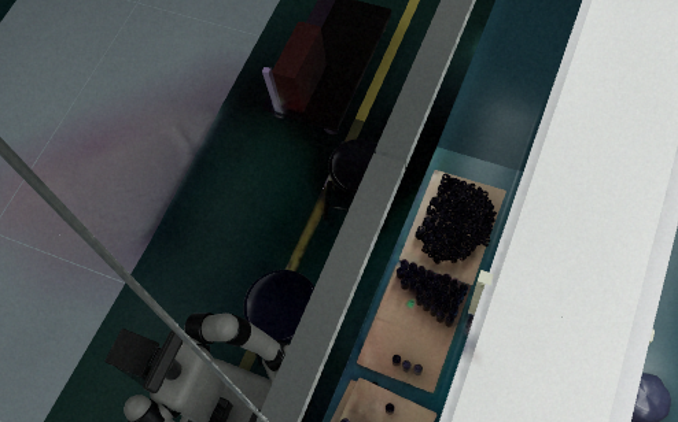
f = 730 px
Q: Which is nearer in depth, the tan cardboard sheet at x=415, y=339 or the dark red box at x=297, y=76?
A: The tan cardboard sheet is closest.
Q: Point x=472, y=115: how much farther than point x=614, y=315, in feet?
A: By about 2.5 feet.
Q: I want the one farther from the camera, point x=328, y=202 or point x=509, y=266.
A: Point x=328, y=202, by depth.
Q: Any idea how far the tan cardboard sheet at x=415, y=339 is from the dark red box at x=297, y=76, in feet?
A: The distance is about 4.9 feet.
Q: Going by depth from the camera, is point x=309, y=318 the nearer one relative to point x=660, y=354? True or false?
A: true
Q: At what distance from the camera does point x=150, y=263 appear, in feet?
A: The camera is 11.7 feet from point x=150, y=263.
Q: how far point x=614, y=315 from point x=472, y=115
I need it in feet.
A: They're about 3.5 feet apart.
